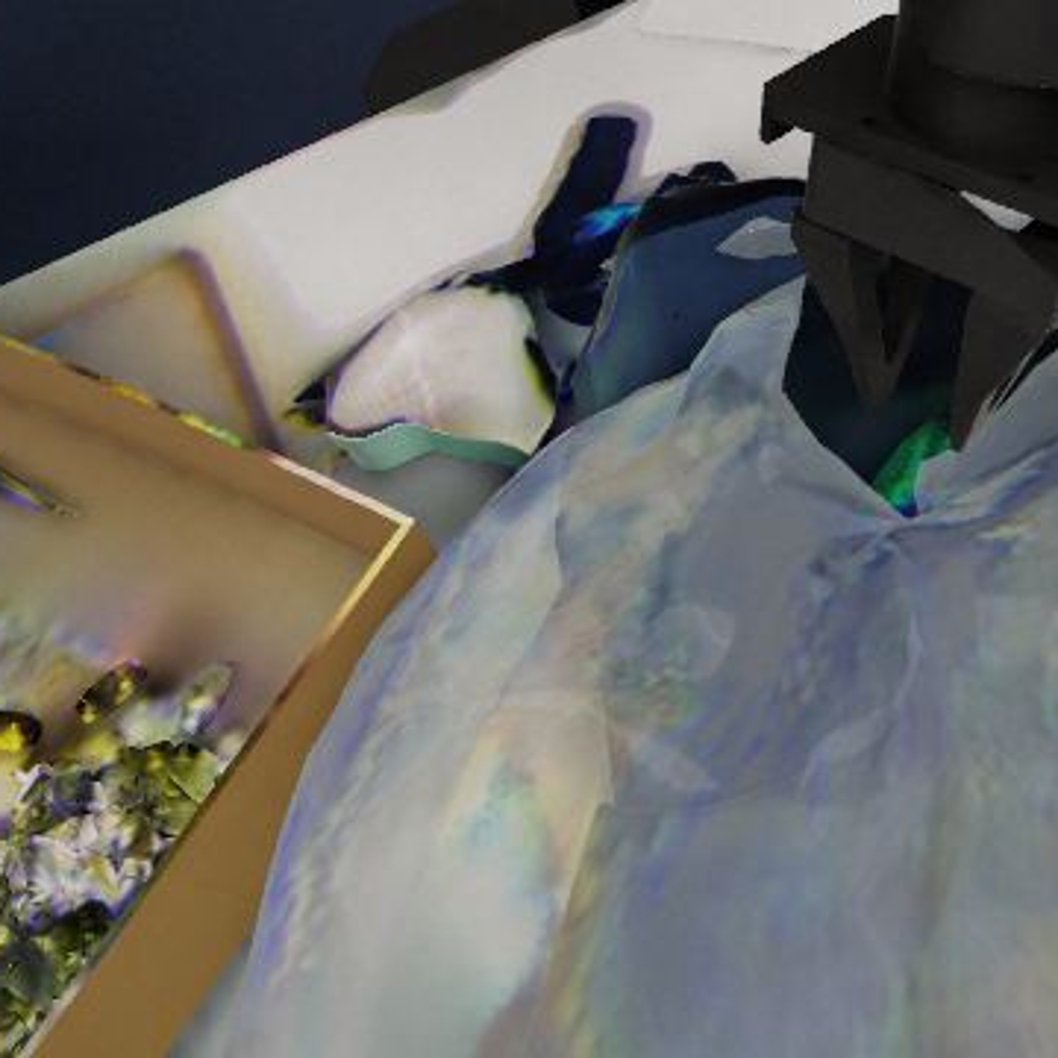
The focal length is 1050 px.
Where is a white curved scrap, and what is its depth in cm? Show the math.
Pixel: (489, 383)
Edge pixels: (329, 376), (552, 367)
Size in the image = √((552 - 329)² + (376 - 367)²) = 223 px
Real size ≈ 8.2 cm
Distance from the camera = focal length × real size / size in the image = 1050 × 8.2 / 223 = 38.6 cm
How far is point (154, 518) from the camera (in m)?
0.41
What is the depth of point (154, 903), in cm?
29.0
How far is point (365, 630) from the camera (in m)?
0.33
